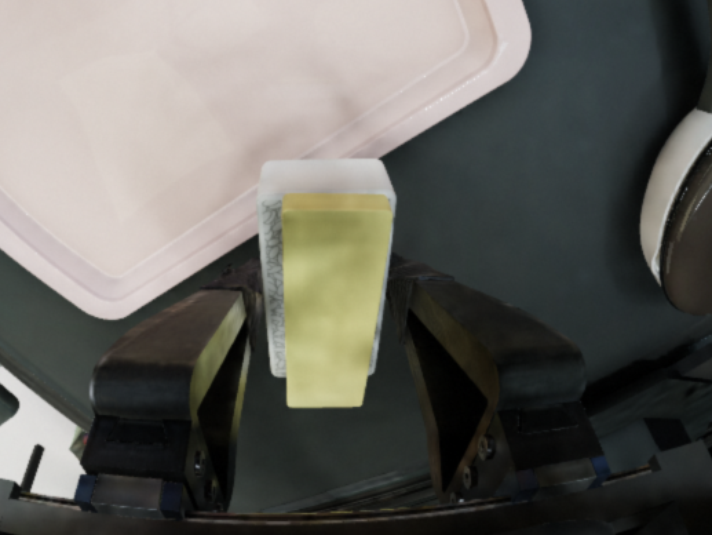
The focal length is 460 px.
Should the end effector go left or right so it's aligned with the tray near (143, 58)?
From the hand's current position, the tray near (143, 58) is to the left.
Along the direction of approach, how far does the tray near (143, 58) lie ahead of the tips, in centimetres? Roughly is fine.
Depth-wise, along the approach, the tray near (143, 58) lies in front of the fingers by 3 cm.
